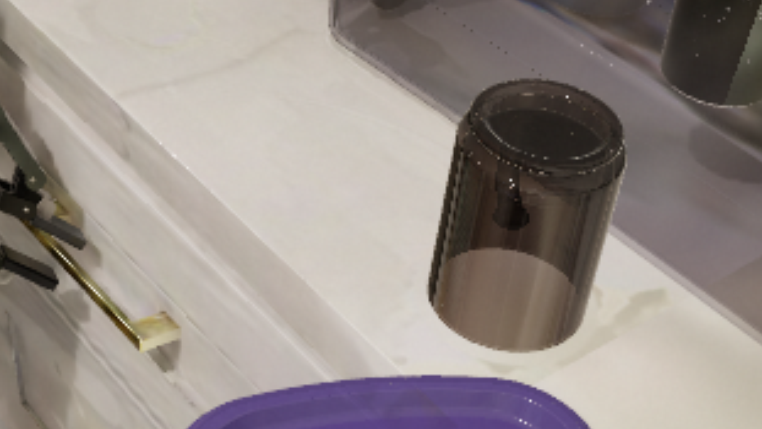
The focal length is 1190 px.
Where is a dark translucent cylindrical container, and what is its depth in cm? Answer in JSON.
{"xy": [542, 143], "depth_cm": 46.3}
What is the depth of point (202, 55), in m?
0.657
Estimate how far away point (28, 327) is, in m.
0.941
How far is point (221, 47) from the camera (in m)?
0.664
